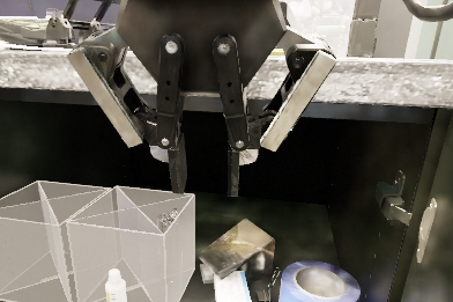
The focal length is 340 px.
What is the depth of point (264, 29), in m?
0.162
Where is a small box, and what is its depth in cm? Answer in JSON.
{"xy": [243, 244], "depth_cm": 62.3}
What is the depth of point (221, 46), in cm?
16.2
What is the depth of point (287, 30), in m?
0.166
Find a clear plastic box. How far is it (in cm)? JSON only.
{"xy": [6, 240], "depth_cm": 50.5}
